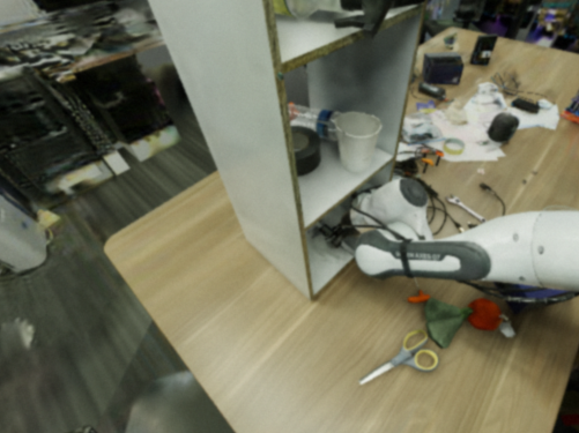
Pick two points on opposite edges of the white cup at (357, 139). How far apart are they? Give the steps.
True size: about 13.0 cm
Edges: (357, 112), (357, 174)
Size in pixels = 174 - 112 = 62 px
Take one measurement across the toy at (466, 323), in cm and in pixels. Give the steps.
True size: about 22.1 cm
Edges: (425, 323), (510, 323)
Size in pixels = 510 - 425 = 85 px
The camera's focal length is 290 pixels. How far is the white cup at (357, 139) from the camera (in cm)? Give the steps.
Depth = focal length * true size / size in pixels = 290 * 13.0 / 62 = 60.8 cm
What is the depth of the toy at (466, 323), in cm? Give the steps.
Depth = focal length * true size / size in pixels = 290 * 22.1 / 85 = 75.4 cm
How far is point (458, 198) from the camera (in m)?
1.00
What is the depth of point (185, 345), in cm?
71.0
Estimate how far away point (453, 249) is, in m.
0.43
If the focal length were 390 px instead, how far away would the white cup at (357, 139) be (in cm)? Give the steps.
Depth = focal length * true size / size in pixels = 390 * 13.0 / 62 = 81.8 cm
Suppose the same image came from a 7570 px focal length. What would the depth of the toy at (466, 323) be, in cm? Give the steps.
Depth = focal length * true size / size in pixels = 7570 * 22.1 / 85 = 1968.2 cm
